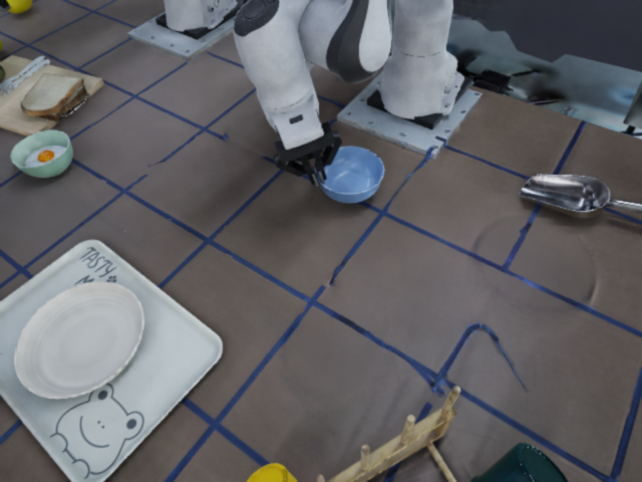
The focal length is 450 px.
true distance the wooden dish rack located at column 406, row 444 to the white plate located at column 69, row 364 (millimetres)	526
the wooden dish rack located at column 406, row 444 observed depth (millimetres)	550
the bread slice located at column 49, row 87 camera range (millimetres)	1113
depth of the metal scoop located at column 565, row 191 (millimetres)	880
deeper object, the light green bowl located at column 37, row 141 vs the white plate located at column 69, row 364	light green bowl
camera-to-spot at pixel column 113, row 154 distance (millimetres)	1024
